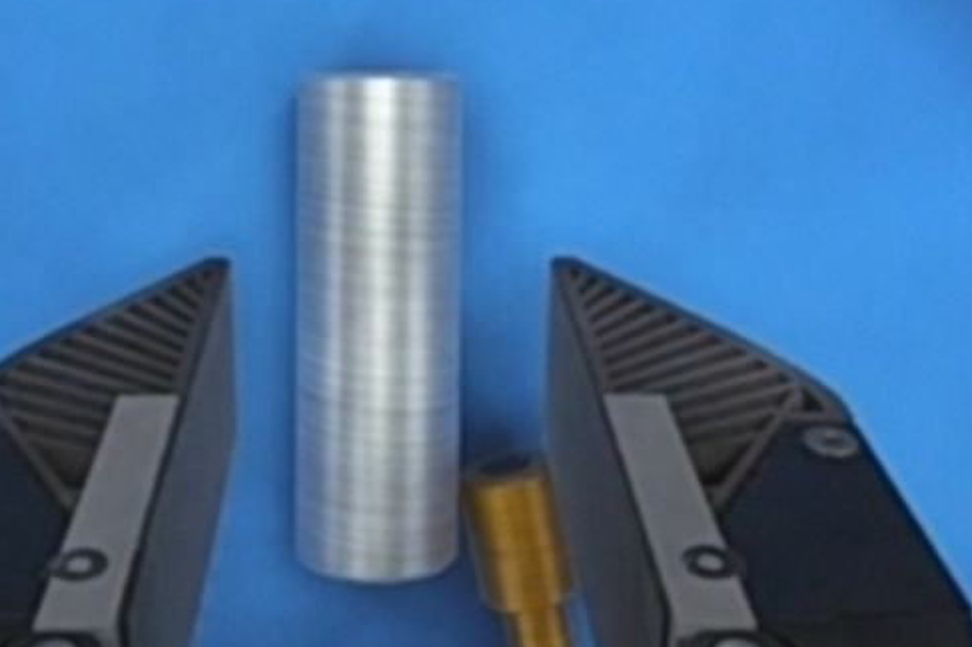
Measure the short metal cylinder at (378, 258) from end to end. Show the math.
Real span ≈ 7.2 cm
Opposite edges: (377, 582), (379, 71)
Span in the image = √((379 − 377)² + (582 − 71)²) = 511 px
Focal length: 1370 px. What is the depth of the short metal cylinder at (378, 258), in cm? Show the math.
Depth = focal length × real span / span in the image = 1370 × 7.2 / 511 = 19.3 cm
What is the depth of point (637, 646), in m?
0.118
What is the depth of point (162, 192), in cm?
21.6
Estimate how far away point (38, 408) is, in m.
0.139
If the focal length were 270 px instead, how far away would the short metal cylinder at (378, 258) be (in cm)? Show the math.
Depth = focal length × real span / span in the image = 270 × 7.2 / 511 = 3.8 cm
